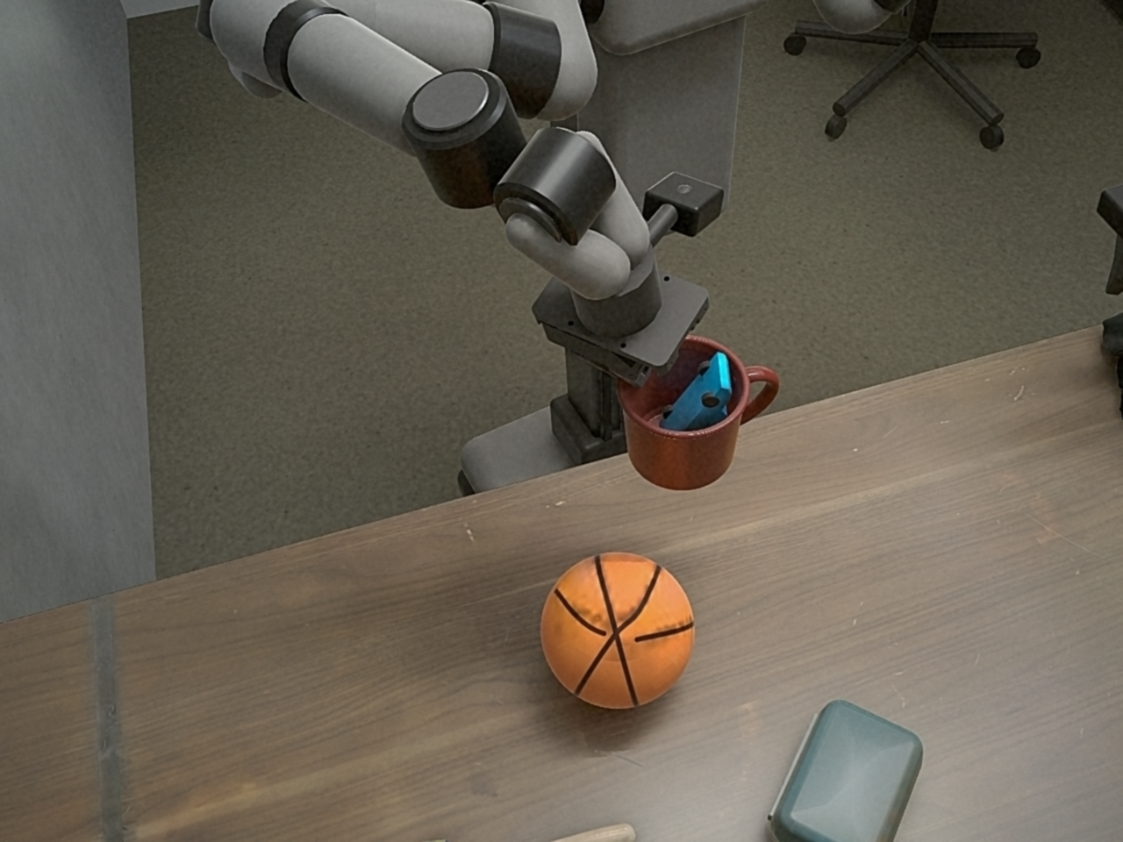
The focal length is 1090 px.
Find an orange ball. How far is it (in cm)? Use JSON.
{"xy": [590, 646], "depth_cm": 78.1}
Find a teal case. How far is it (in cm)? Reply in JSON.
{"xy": [864, 794], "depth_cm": 75.7}
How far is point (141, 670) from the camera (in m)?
0.90
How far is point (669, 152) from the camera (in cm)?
120.1
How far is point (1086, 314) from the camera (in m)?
2.27
